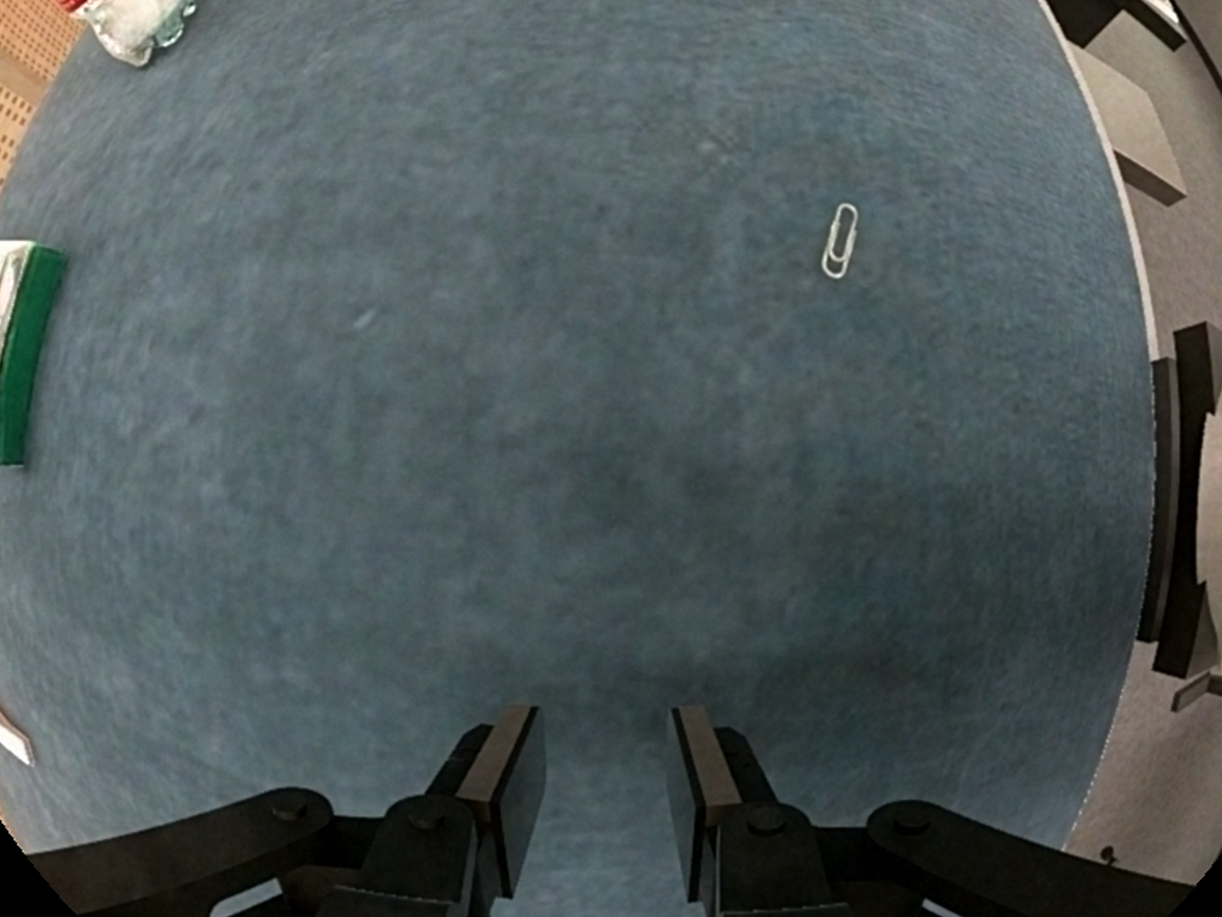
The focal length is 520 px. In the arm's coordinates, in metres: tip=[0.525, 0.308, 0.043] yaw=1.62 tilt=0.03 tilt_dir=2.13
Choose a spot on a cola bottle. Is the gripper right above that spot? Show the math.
Cola bottle: at (172, 28)
Spot straight below the gripper: (606, 676)
Offset right in the image: about -0.243 m
Offset up in the image: about 0.283 m
Image right, in the arm's axes = (cos(yaw), sin(yaw)) = (cos(1.62), sin(1.62)) = (-0.049, 0.999)
Image up, in the arm's axes = (-sin(yaw), cos(yaw)) = (-0.999, -0.049)
Move = offset right * image right + offset up * image up = -0.243 * (-0.049, 0.999) + 0.283 * (-0.999, -0.049) = (-0.271, -0.257) m
New position = tip + move = (0.525, 0.308) + (-0.271, -0.257) = (0.254, 0.051) m
Length of the move = sqrt((-0.271)^2 + (-0.257)^2) = 0.373 m
Lined up (within 0.02 m)? 0.373 >= 0.02, so no
